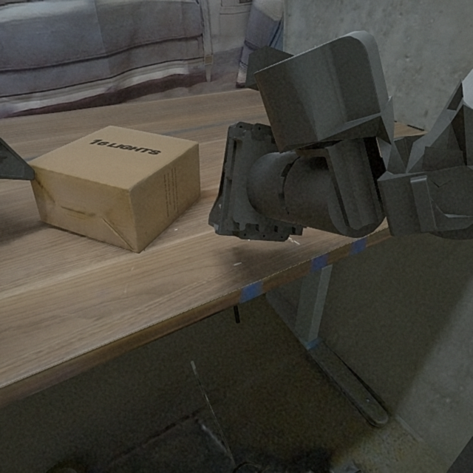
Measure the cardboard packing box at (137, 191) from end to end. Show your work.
Actual size: about 19.9 cm
Opposite edges: (34, 172), (194, 202)
Apparent size = sqrt((194 - 34)^2 + (202 - 172)^2) = 163 px
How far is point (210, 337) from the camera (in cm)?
144.9
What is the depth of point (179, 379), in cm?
129.3
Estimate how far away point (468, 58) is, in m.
0.740
